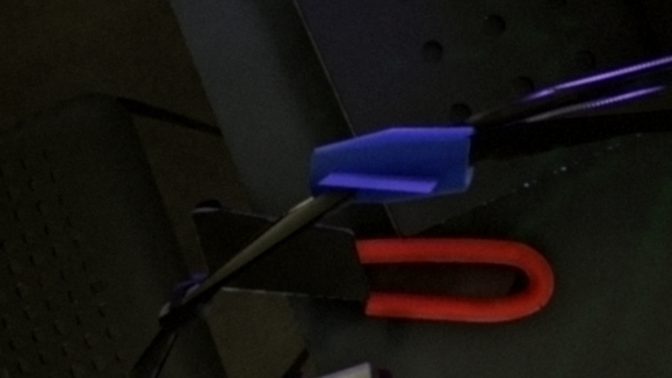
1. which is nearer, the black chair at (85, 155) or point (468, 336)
Point (468, 336), it seems.
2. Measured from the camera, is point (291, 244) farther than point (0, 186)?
Nope.
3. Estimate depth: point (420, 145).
Point (420, 145) sits about 6.4 cm away.
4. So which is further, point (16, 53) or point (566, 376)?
My answer is point (16, 53).
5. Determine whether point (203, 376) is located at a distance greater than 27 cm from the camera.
Yep.
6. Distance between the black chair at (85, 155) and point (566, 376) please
47.9 cm
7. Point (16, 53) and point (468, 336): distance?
They're about 104.1 cm apart.
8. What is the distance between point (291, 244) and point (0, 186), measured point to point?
47.3 cm
